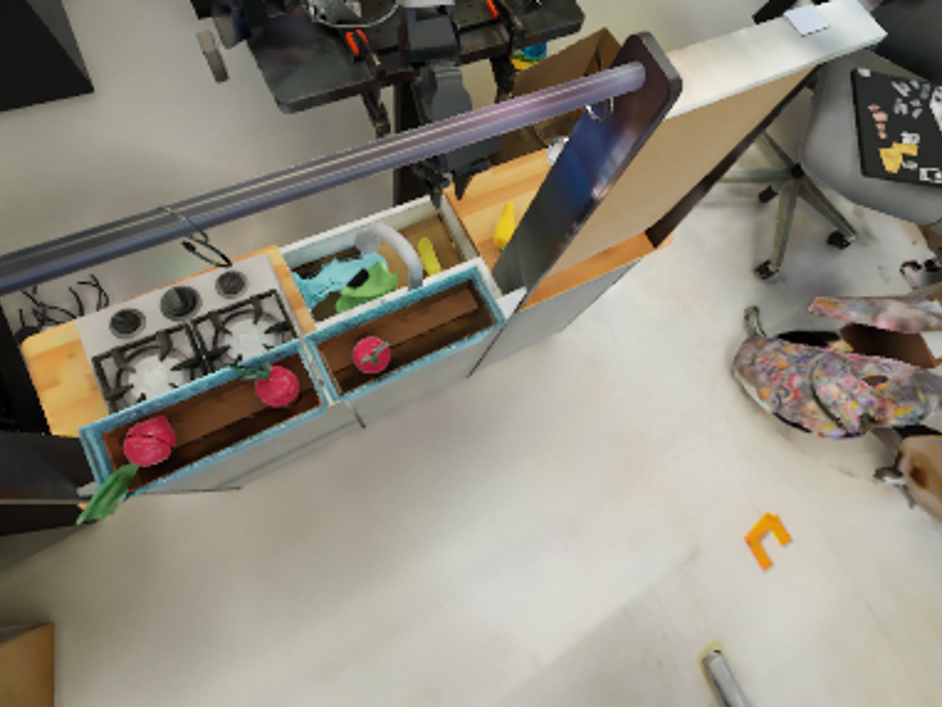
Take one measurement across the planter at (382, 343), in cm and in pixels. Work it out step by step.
True span ≈ 26.5 cm
Opposite edges: (319, 372), (493, 294)
Span in pixels = √((493 - 319)² + (372 - 294)²) = 191 px
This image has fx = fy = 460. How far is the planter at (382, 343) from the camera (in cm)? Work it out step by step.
Distance from the camera = focal length × true span / span in pixels = 460 × 26.5 / 191 = 63.8 cm
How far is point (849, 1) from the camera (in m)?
0.492
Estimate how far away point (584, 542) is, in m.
1.320
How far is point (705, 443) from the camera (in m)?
1.467
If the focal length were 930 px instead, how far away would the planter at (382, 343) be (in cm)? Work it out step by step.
Distance from the camera = focal length × true span / span in pixels = 930 × 26.5 / 191 = 129.0 cm
